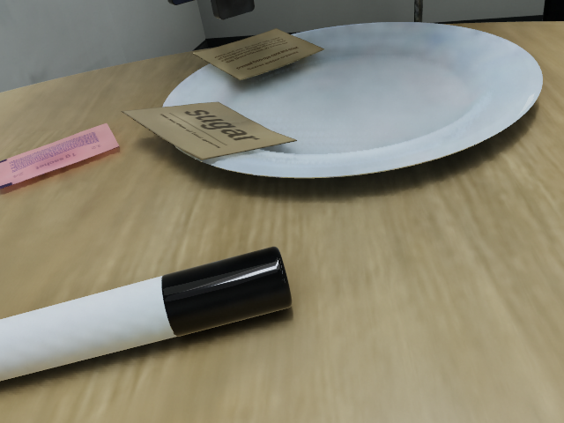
From where the picture was taken, the small brown packet at [284, 50] is about 321 millimetres away.
From where the picture was taken, the white pen at [130, 327] is about 144 millimetres away.
From where the picture was taken, point [524, 152] is about 210 millimetres away.
From where the picture was taken, point [124, 189] is about 234 millimetres away.
From where the picture was taken, the brown sugar packet at [193, 130] is about 241 millimetres away.
